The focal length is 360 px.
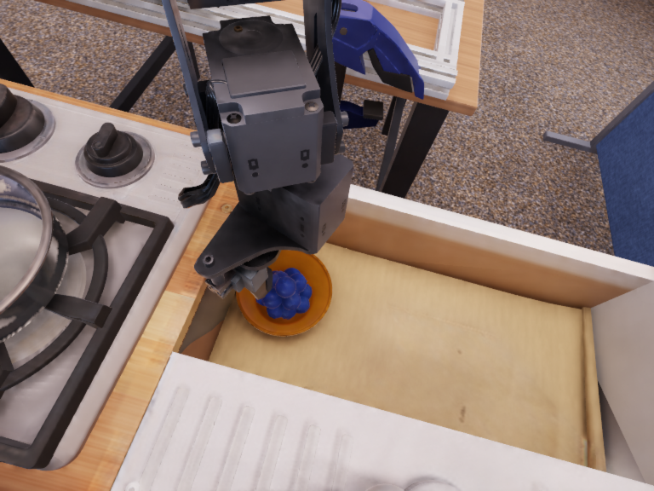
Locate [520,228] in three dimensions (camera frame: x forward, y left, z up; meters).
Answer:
(0.940, -0.504, 0.045)

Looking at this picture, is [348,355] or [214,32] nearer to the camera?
[214,32]

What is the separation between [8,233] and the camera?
19.3 cm

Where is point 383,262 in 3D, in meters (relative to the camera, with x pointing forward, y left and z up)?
(0.351, -0.055, -0.017)

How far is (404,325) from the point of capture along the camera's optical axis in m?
0.326

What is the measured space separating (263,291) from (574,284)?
0.886 ft

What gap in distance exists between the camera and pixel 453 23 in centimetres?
37.0

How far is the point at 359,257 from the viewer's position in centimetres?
35.2

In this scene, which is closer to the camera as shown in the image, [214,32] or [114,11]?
[214,32]

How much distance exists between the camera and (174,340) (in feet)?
0.684

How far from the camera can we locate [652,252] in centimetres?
78.6

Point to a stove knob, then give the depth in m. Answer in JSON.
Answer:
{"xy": [106, 144], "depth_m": 0.229}

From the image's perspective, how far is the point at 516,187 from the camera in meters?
1.004

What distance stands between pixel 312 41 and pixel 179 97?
3.467 feet

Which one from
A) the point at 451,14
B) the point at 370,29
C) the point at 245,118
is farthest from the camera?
the point at 451,14

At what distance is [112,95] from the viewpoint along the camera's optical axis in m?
0.999

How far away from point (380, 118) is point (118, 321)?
0.286m
